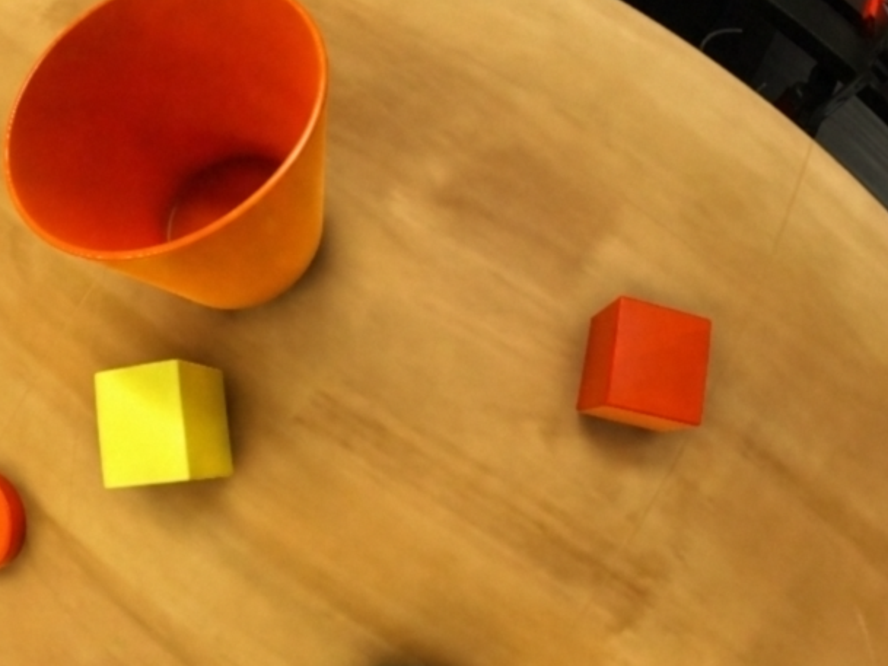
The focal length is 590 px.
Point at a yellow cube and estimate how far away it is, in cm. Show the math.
Position in the image: (184, 418)
Opposite edges: (155, 362), (169, 482)
Span in pixels = √((169 - 155)² + (482 - 362)²) = 121 px
Physical span ≈ 3.4 cm
Distance from the camera = focal length × physical span / span in pixels = 590 × 3.4 / 121 = 16.6 cm
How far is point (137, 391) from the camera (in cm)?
15.6
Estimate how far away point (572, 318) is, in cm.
18.7
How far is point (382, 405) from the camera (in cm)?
18.4
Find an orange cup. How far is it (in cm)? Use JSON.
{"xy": [159, 108], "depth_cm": 15.3}
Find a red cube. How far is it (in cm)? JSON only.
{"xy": [643, 366], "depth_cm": 15.7}
